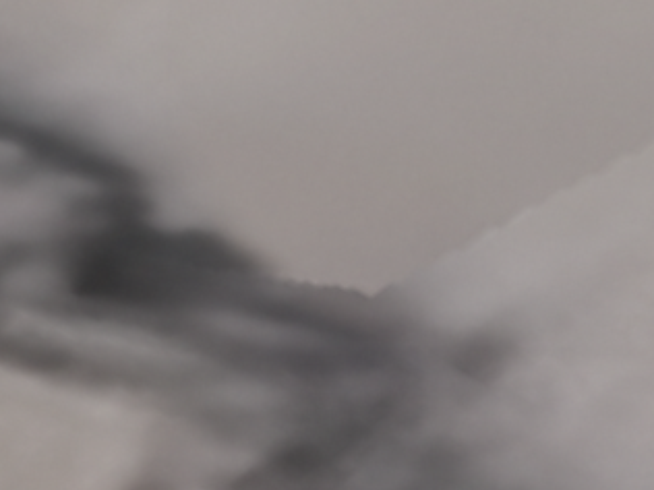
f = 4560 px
**How far is it from pixel <361, 106> over to pixel <137, 418>? (Unit: centimeters) Just the number.**
7.4

**Compute the depth of pixel <137, 418> in camera coordinates. (Unit: centimeters) Just the number.**
68.8

**Camera-to-pixel <363, 352> range? (Unit: centimeters) Just the number.**
69.4

**What's the length of the vector from pixel <253, 443> to pixel <456, 362>? (Unit: centimeters) Just the number.**
3.4

**Checking: how far is pixel <361, 106> from my camera right now? (Unit: centimeters) Just the number.**
73.2

**Please tell me the depth of pixel <315, 323> as seen from the camera. (Unit: centimeters) Just the number.**
69.9

**Length of the straight line joining pixel <363, 352> and pixel <216, 460>? (Unit: centimeters) Just the number.**
3.0

**Work out how far pixel <216, 460> is from the camera's viewpoint. (Unit: centimeters) Just the number.**
68.1

